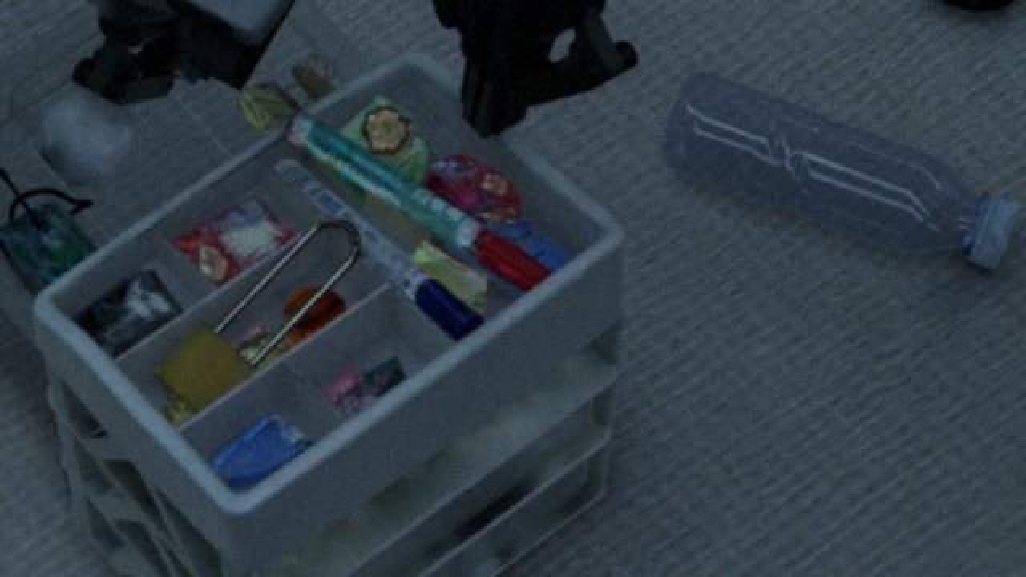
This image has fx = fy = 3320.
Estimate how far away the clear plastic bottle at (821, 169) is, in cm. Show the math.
Real size ≈ 16.5 cm
Edge pixels: (670, 113), (979, 227)
Size in the image = √((979 − 670)² + (227 − 113)²) = 329 px
Distance from the camera = focal length × real size / size in the image = 3320 × 16.5 / 329 = 166.5 cm
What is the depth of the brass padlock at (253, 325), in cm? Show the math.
Real size ≈ 10.5 cm
Edge pixels: (174, 395), (358, 234)
Size in the image = √((358 − 174)² + (395 − 234)²) = 244 px
Distance from the camera = focal length × real size / size in the image = 3320 × 10.5 / 244 = 142.9 cm
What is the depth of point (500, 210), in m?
1.454
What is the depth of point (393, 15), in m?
1.762
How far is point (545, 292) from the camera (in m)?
1.402
